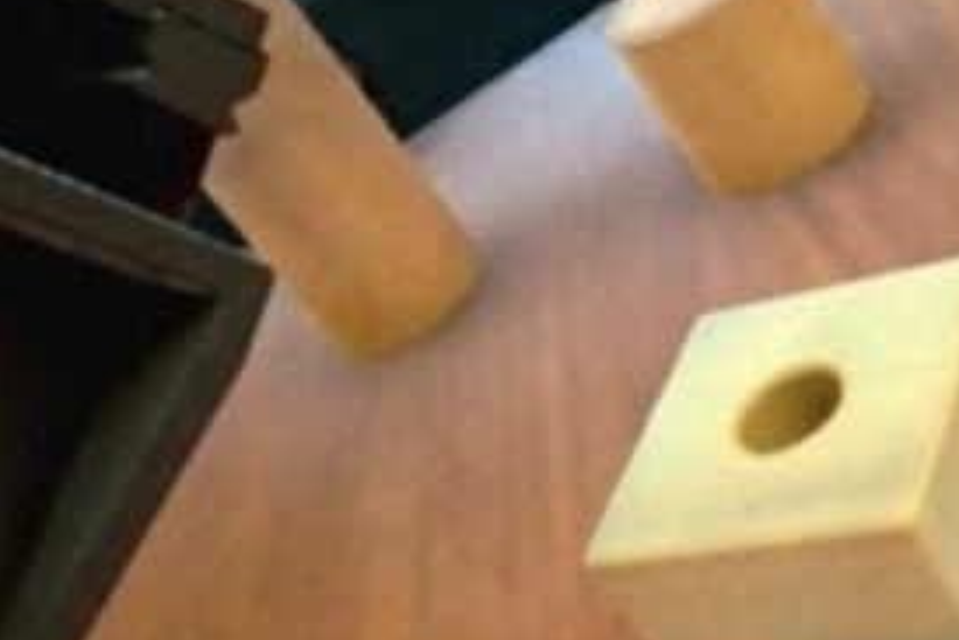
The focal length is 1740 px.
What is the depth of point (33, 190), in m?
0.125
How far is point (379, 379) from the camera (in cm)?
29.2
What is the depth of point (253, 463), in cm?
29.5
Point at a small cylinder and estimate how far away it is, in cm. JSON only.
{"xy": [747, 113], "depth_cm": 25.6}
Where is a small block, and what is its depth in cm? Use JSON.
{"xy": [757, 508], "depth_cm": 13.2}
